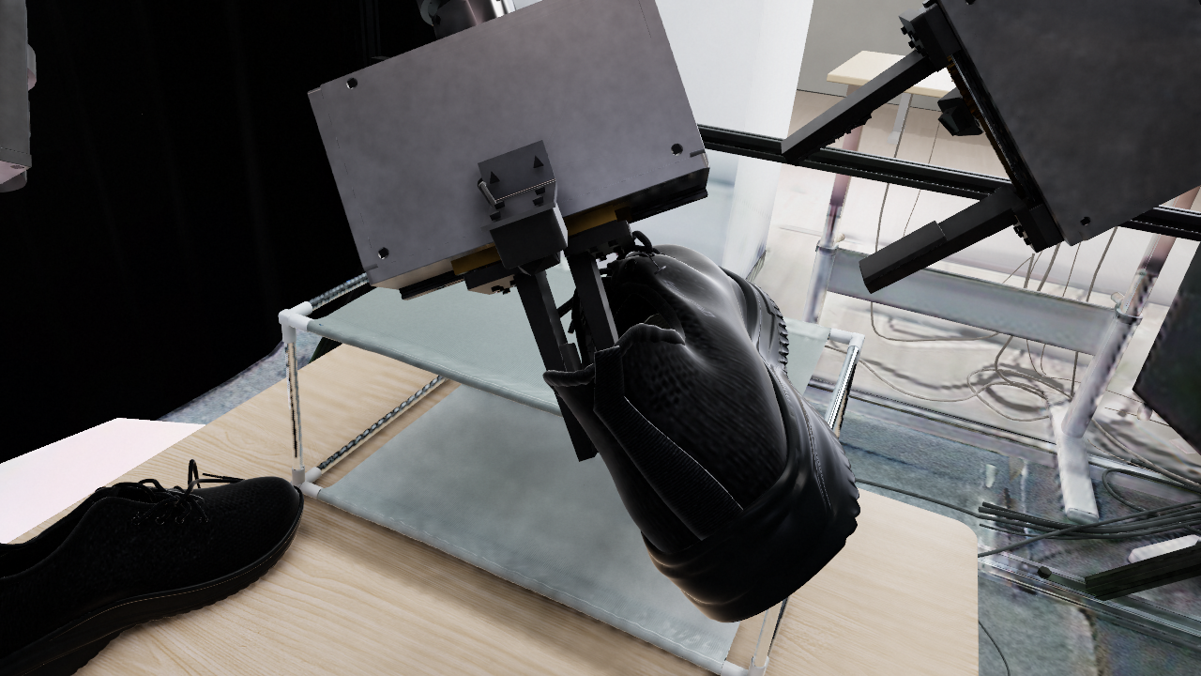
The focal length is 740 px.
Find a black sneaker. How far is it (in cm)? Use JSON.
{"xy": [726, 408], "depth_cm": 26.5}
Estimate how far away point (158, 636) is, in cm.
58.5
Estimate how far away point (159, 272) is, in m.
1.687
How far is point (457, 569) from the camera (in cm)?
67.2
